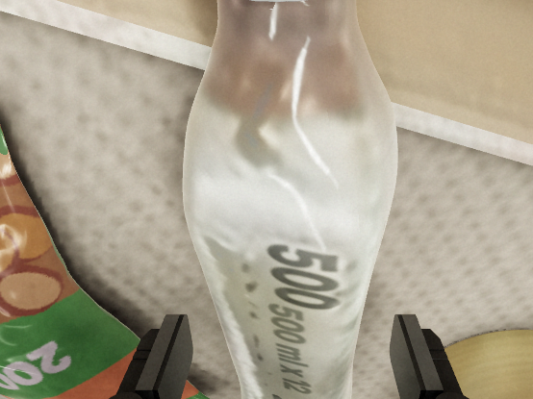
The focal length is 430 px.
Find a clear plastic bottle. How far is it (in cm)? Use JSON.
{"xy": [288, 221], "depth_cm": 9.0}
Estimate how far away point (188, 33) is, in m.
0.108
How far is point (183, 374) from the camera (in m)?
0.152
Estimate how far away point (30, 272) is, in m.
0.156
